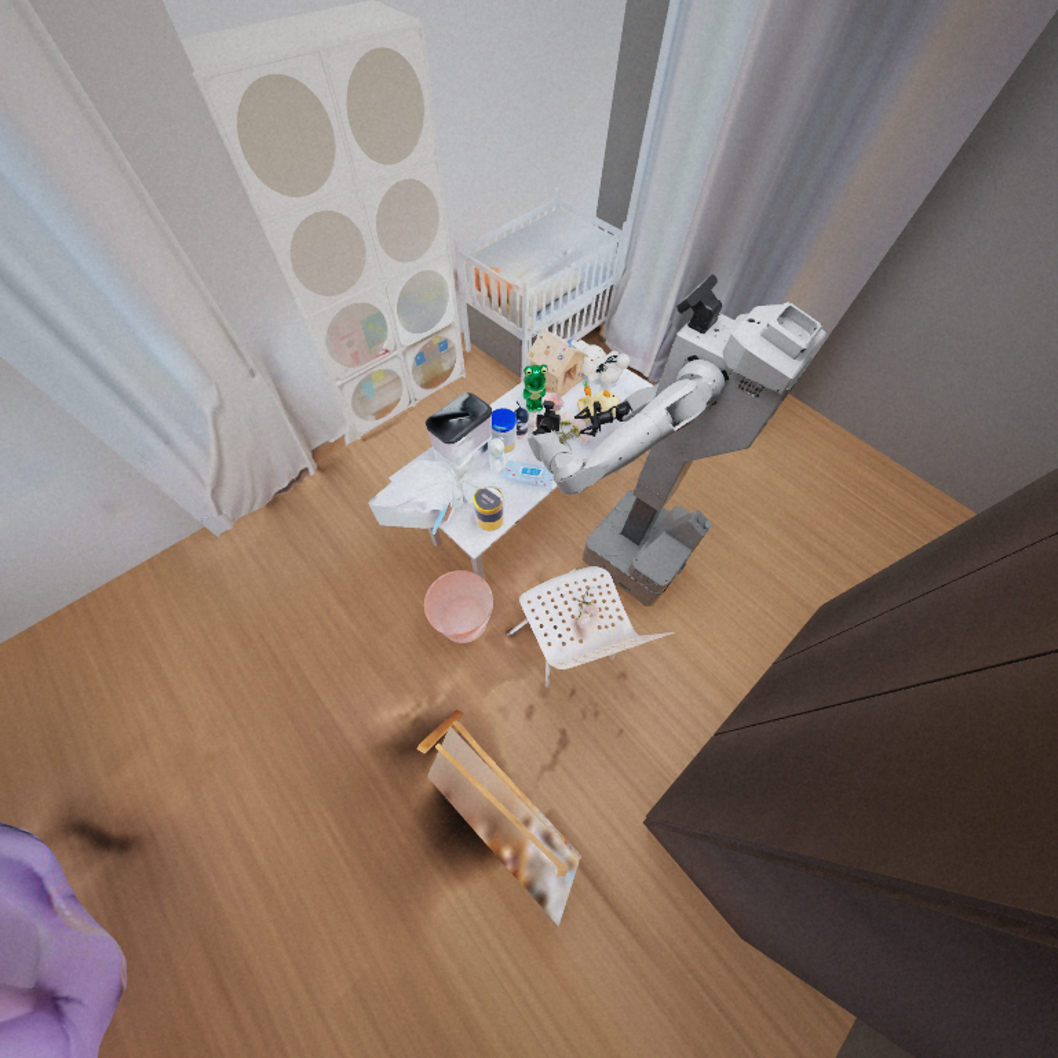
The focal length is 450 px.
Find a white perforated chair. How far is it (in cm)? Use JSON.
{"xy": [573, 648], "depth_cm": 205.5}
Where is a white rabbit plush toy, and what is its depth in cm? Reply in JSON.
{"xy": [612, 365], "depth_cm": 242.3}
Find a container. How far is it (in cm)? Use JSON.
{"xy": [464, 458], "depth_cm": 201.6}
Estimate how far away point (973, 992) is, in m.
0.687
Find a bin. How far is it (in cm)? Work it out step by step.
Pixel: (469, 616)
Edge pixels: (444, 634), (474, 573)
Apparent size = √((474 - 444)² + (634 - 573)²) = 68 px
Actual size ≈ 35.1 cm
Depth = focal length × actual size / apparent size = 450 × 35.1 / 68 = 232.3 cm
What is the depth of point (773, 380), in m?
1.308
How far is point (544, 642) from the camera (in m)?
2.065
